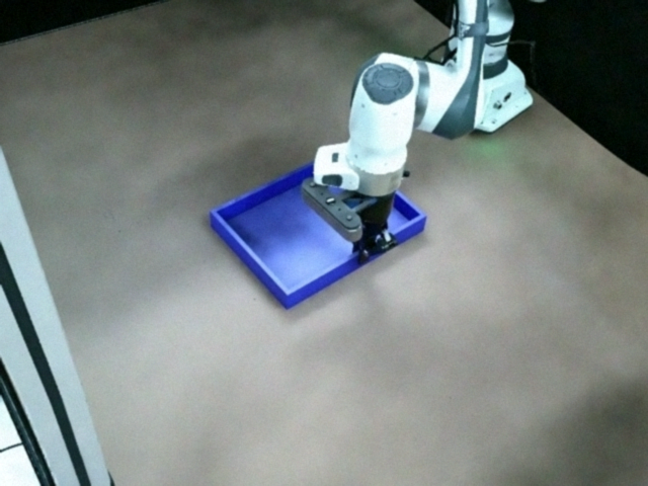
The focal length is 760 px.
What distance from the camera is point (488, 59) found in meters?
1.43

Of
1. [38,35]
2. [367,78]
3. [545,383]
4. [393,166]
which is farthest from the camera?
[38,35]

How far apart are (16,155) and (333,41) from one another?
73.7 cm

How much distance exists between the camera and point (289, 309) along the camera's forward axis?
1224mm

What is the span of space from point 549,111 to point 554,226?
0.34m

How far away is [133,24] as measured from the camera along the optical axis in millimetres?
1731

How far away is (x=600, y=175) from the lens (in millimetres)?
1489

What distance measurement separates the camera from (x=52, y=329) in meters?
0.48

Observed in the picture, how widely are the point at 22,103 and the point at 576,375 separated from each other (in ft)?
3.79

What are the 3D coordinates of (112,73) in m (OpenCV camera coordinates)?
(-0.445, -0.357, 1.606)

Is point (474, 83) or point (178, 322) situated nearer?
point (474, 83)

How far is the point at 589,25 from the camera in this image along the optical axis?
4.804 feet

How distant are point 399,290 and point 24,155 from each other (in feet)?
2.43

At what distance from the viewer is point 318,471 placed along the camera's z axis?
104.3 centimetres

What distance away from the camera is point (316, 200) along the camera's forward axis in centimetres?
111.4

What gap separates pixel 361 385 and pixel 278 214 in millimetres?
369

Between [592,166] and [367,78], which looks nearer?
[367,78]

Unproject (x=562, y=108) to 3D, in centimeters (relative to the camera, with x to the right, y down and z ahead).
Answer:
(50.3, -28.3, 160.8)

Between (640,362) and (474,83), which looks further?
(640,362)

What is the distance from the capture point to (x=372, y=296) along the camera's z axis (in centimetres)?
125.3

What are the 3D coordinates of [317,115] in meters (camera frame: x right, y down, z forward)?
(-0.013, -0.259, 1.556)

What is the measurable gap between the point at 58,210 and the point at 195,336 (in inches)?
14.61

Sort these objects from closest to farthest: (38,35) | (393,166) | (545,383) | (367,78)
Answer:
(367,78) → (393,166) → (545,383) → (38,35)
